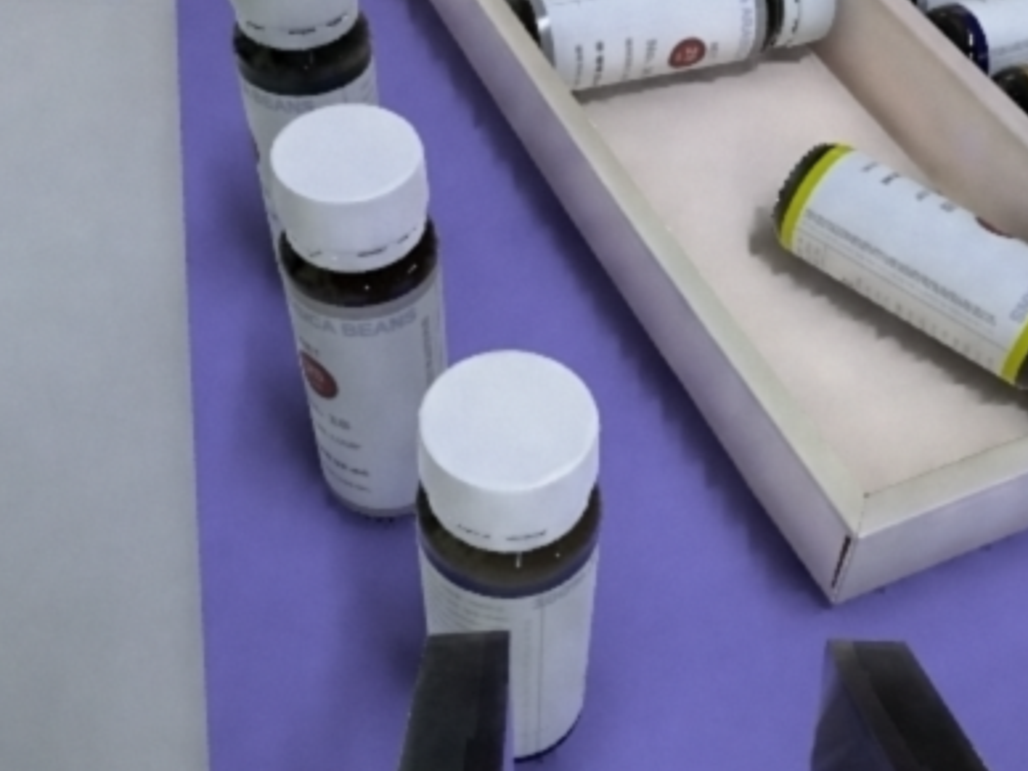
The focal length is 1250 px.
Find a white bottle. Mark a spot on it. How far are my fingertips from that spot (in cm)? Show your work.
Where the fingertips would meet: at (649, 737), depth ≈ 11.0 cm
White bottle: at (986, 298), depth ≈ 23.6 cm
Forward = object depth − fingertip depth = 23.6 − 11.0 = 12.6 cm
Right of the fingertips ≈ 7.5 cm
Down from the fingertips ≈ -5.4 cm
Total distance = √(forward² + right² + down²) = √(12.6² + 7.5² + (-5.4)²) = 15.6 cm
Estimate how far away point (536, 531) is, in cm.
14.7
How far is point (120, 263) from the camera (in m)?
0.27
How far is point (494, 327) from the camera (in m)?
0.26
